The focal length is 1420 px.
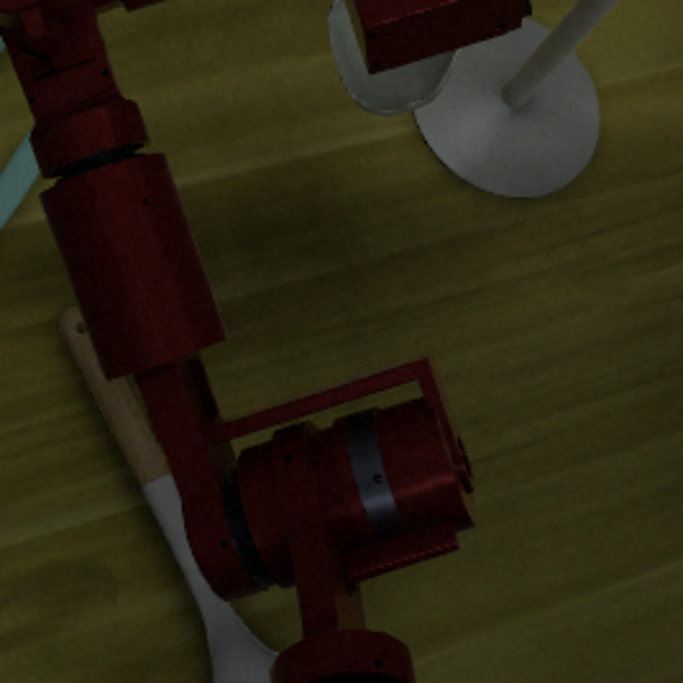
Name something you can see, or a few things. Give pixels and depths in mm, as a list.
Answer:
- white utensil rack (535,83): 958 mm

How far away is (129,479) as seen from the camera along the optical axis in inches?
33.51

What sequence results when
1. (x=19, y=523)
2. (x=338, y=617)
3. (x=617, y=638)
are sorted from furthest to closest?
(x=617, y=638) > (x=19, y=523) > (x=338, y=617)

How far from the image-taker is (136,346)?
0.61m

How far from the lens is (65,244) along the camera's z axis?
61.8 cm

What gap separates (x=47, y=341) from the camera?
2.826ft

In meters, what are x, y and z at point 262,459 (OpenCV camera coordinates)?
(-0.035, 0.052, 0.621)

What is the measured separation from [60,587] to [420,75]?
14.31 inches

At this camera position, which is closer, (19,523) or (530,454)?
(19,523)

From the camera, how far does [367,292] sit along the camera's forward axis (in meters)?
0.93

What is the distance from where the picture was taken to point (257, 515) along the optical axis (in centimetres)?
60.8

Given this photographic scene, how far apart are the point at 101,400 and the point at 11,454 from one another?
0.06m

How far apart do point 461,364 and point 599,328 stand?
10.8cm

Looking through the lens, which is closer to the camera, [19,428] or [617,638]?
[19,428]

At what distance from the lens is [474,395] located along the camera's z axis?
93.6 centimetres

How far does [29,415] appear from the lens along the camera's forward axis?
2.771ft

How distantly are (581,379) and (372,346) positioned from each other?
0.15 metres

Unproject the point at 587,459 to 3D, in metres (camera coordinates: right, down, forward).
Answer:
(0.163, 0.079, 0.947)
